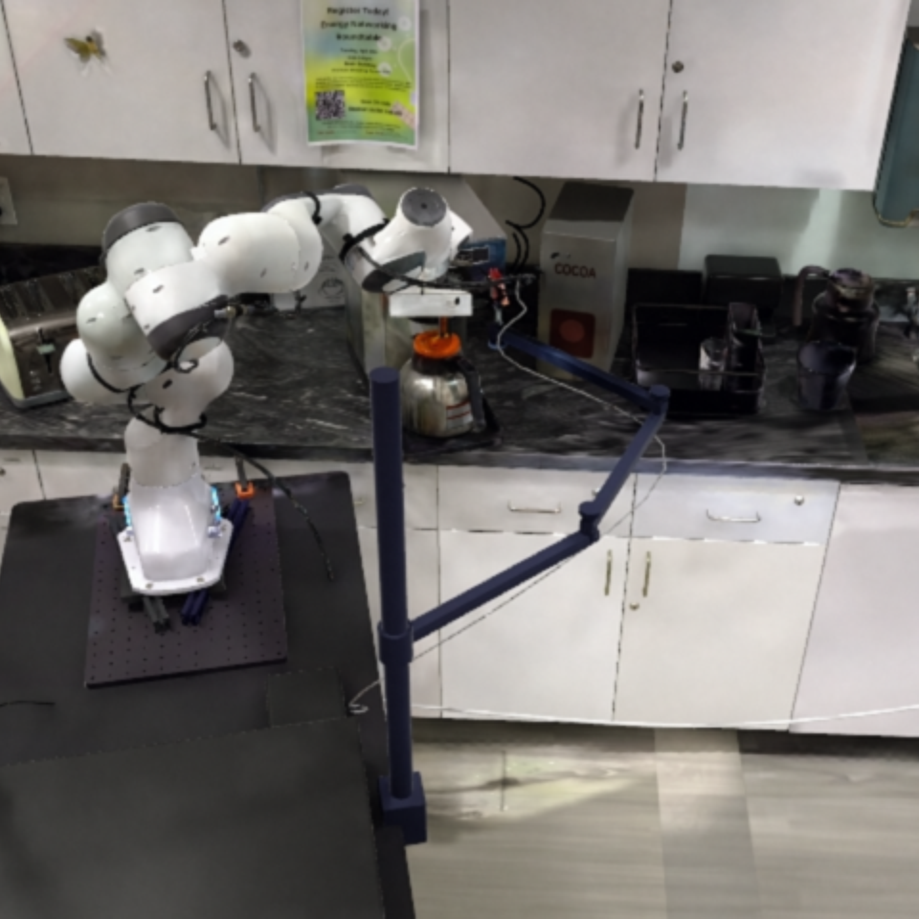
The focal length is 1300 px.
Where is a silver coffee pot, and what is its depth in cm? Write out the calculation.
Location: (454, 404)
Opposite edges: (435, 358), (445, 438)
Span in the image = sqrt((445 - 435)^2 + (438 - 358)^2) = 81 px
True span ≈ 16.1 cm
Depth = focal length * true span / span in the image = 1300 * 16.1 / 81 = 258.4 cm
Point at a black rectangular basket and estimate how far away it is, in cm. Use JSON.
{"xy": [678, 366], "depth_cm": 282.8}
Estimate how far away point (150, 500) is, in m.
2.10
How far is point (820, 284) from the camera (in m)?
3.00
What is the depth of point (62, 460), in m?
2.58
